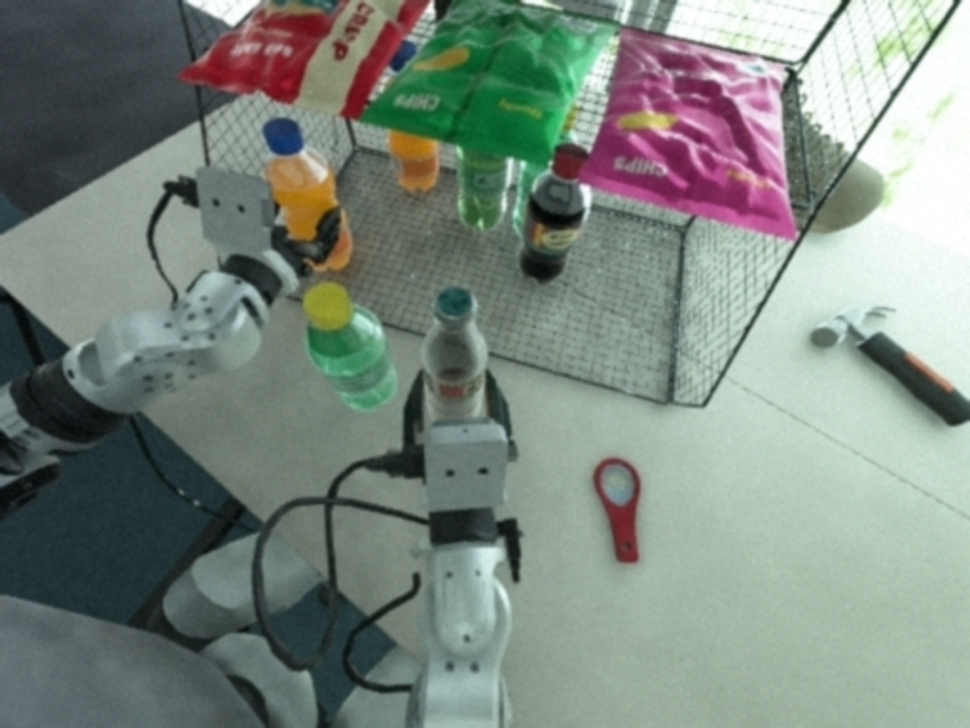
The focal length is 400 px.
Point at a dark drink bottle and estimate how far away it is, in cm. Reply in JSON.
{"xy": [550, 211], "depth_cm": 38.5}
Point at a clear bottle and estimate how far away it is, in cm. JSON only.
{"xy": [459, 357], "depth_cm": 28.5}
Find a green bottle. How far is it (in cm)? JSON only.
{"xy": [364, 382], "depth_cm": 34.2}
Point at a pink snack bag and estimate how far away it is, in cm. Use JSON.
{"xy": [709, 141], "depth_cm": 28.3}
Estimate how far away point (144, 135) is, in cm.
85.6
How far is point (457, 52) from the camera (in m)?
0.302
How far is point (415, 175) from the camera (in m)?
0.520
